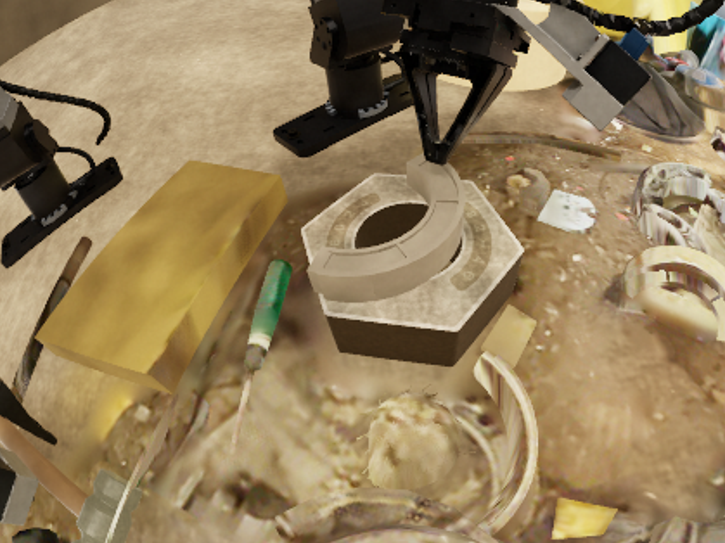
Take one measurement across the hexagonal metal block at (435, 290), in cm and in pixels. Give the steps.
Real span ≈ 12.8 cm
Edges: (355, 354), (510, 231)
Span in pixels = √((510 - 355)² + (354 - 231)²) = 198 px
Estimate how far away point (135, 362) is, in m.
0.225
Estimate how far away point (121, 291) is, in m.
0.262
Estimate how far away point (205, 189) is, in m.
0.331
